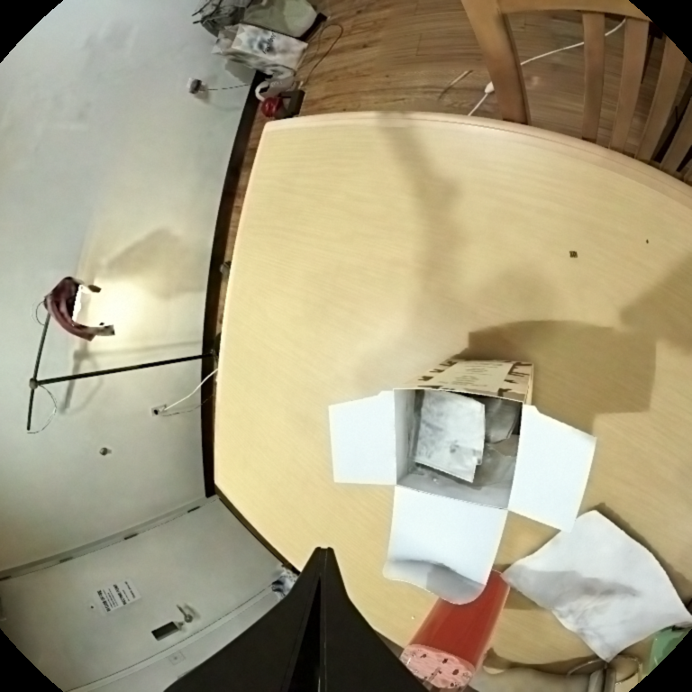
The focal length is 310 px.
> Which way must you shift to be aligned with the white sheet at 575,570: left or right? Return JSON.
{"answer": "right"}
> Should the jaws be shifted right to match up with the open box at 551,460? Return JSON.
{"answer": true}
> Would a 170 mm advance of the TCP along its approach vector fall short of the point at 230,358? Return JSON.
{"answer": true}
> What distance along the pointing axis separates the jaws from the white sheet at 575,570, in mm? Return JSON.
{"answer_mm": 132}
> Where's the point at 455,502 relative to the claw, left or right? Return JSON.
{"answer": "right"}
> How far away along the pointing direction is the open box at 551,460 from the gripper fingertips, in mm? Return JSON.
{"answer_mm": 39}
